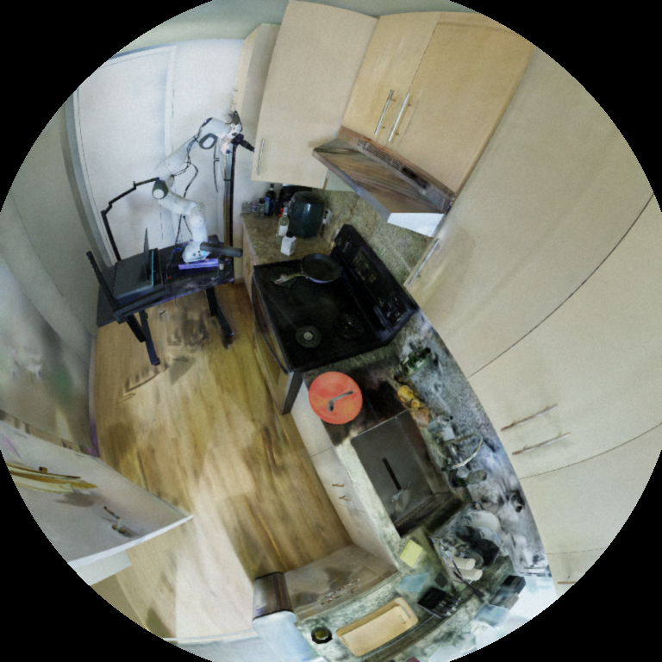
(1) Compared to point (x=507, y=120), how much farther from the lens is the black pan seen at (x=319, y=269)?
Solution: 1.25 m.
(2) How far is the cabinet door seen at (x=290, y=129) from me, looking through this camera?
Solution: 0.90 m.
(3) Say the depth of the black air fryer seen at (x=307, y=206).
Solution: 1.63 m.
(4) Give the depth of point (x=165, y=310) relative to the camera.
Solution: 2.16 m.
(5) Which is the far one, point (x=215, y=409) or point (x=440, y=410)?
Solution: Point (x=215, y=409).
(6) Point (x=205, y=165) further away than point (x=568, y=276)?
Solution: Yes.
(7) For this image, determine the depth of point (x=207, y=320).
Solution: 2.25 m.
(8) Estimate how far the black pan seen at (x=319, y=269) lies from point (x=205, y=165) in the physical scene.
Solution: 1.89 m.
